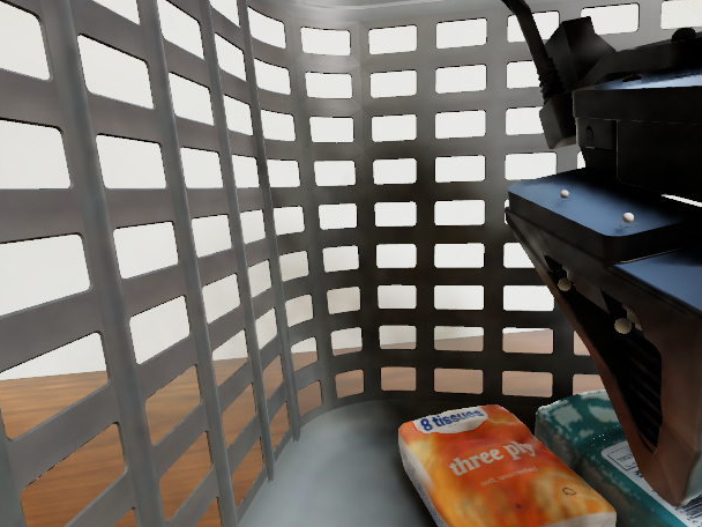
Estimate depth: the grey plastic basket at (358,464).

Roughly 220 millimeters.

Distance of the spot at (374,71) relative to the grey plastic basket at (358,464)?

My estimate is 200 millimeters.

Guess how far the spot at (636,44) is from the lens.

Somewhere near 215 millimeters.

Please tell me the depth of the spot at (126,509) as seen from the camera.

I'd estimate 109 millimeters.

